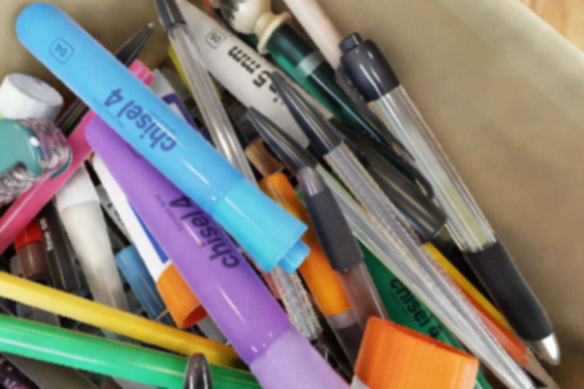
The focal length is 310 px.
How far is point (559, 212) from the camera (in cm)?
8.6
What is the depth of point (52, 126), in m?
0.11
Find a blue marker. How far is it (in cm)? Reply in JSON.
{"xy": [169, 137], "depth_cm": 8.9}
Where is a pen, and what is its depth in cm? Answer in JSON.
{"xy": [382, 78], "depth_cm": 9.4}
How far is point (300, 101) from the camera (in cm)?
9.0
